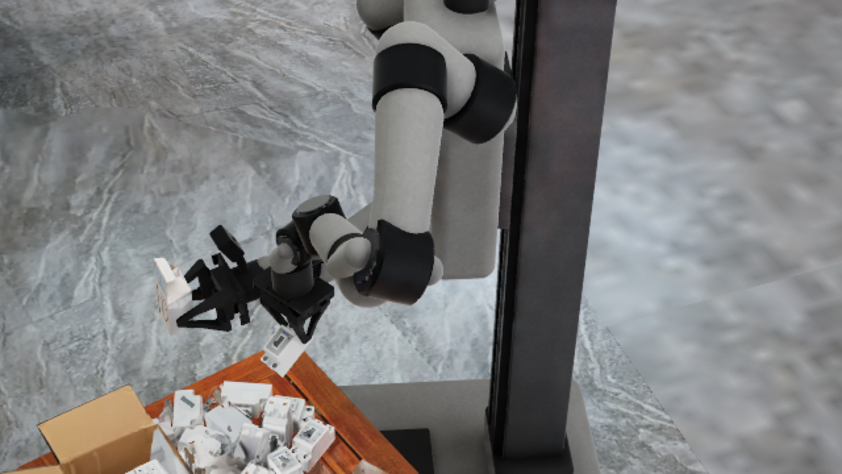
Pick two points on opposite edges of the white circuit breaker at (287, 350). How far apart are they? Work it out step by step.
True span ≈ 4.9 cm
Opposite edges: (271, 337), (297, 358)
Apparent span = √((297 - 271)² + (358 - 337)²) = 33 px
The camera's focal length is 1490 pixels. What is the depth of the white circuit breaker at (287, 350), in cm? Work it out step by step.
Depth = focal length · true span / apparent span = 1490 · 4.9 / 33 = 221.2 cm
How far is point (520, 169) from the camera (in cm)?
203.1
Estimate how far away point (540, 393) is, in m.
2.313
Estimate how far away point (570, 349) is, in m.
2.256
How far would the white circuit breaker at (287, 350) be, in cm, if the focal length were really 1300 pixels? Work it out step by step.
Depth = focal length · true span / apparent span = 1300 · 4.9 / 33 = 193.0 cm
